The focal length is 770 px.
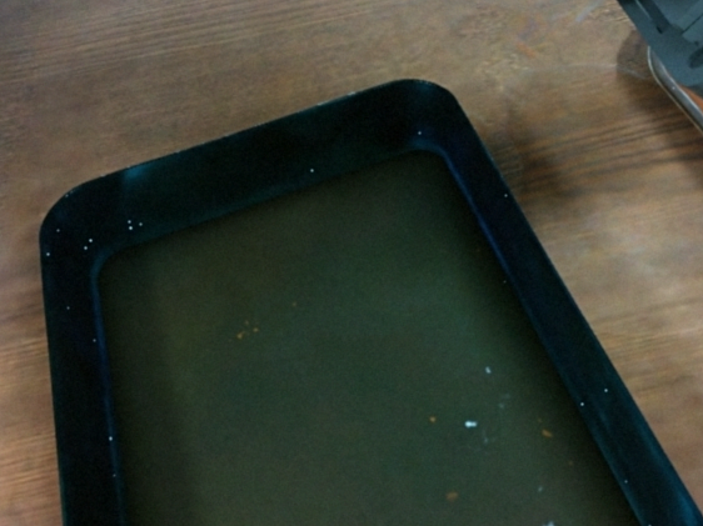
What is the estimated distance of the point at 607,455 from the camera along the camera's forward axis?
0.887 ft

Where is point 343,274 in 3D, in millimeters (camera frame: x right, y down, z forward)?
(-3, 5, 336)

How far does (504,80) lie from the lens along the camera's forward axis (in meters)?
0.40

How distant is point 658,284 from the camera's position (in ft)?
1.04

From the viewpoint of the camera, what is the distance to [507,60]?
0.41 m

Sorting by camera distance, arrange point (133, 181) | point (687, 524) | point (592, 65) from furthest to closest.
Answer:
point (592, 65) > point (133, 181) > point (687, 524)

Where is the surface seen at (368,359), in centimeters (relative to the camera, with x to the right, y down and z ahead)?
(0.7, 3.8, 31.1)

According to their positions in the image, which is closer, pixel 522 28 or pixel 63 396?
pixel 63 396

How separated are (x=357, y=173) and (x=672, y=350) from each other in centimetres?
16.1

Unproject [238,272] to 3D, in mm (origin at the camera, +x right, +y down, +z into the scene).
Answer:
(-50, 4, 345)

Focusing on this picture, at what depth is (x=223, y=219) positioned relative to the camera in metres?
0.36

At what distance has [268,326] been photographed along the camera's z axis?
0.33 m

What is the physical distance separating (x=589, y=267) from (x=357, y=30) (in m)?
0.20

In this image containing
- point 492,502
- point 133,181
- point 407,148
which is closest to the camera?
point 492,502

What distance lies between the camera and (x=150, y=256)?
1.176 feet

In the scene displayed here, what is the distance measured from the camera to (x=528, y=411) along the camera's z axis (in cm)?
28.7

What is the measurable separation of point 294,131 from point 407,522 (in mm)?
173

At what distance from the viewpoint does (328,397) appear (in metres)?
0.30

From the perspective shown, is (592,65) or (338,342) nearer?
(338,342)

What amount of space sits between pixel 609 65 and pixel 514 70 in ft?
0.16

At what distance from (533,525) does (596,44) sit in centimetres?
25.7

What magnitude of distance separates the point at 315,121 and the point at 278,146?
0.02 m
